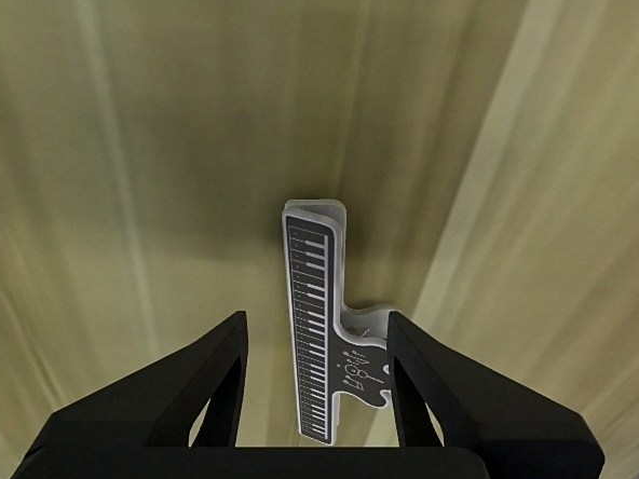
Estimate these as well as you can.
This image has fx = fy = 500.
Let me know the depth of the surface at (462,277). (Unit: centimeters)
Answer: 18.4 cm, roughly.
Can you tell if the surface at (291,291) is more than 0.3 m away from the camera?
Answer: No
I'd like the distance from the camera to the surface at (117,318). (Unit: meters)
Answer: Its depth is about 0.201 m.
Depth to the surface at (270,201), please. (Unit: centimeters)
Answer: Around 16.0 cm.
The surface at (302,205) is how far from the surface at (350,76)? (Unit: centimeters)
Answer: Best guess: 4.4 cm.
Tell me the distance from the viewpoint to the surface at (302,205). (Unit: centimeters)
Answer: It's 15.7 cm away.
